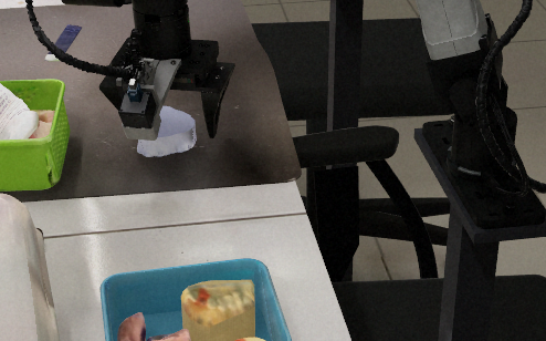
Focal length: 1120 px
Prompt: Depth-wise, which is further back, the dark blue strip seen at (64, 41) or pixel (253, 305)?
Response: dark blue strip seen at (64, 41)

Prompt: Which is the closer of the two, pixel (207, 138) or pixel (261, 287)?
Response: pixel (261, 287)

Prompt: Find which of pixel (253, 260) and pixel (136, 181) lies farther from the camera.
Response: pixel (136, 181)

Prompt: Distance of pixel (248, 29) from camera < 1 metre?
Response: no

